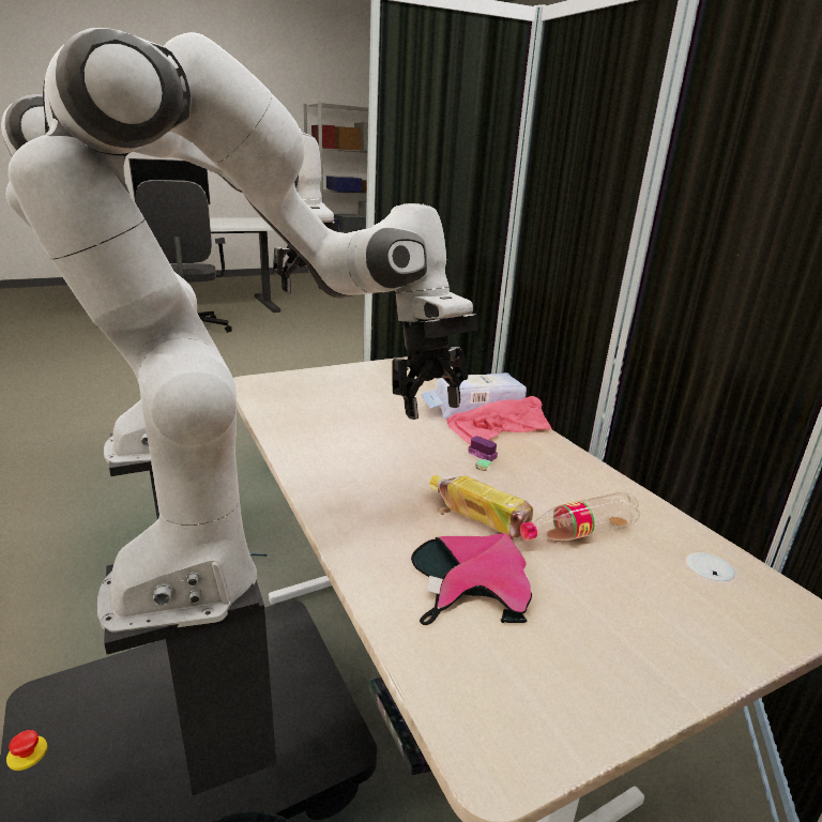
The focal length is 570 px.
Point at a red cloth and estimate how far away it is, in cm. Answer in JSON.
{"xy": [491, 424], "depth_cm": 143.2}
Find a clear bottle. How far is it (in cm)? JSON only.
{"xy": [590, 521], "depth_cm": 102.3}
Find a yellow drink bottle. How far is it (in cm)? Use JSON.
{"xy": [511, 510], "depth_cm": 102.8}
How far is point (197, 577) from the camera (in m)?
0.798
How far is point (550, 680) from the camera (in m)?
0.761
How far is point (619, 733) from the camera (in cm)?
69.4
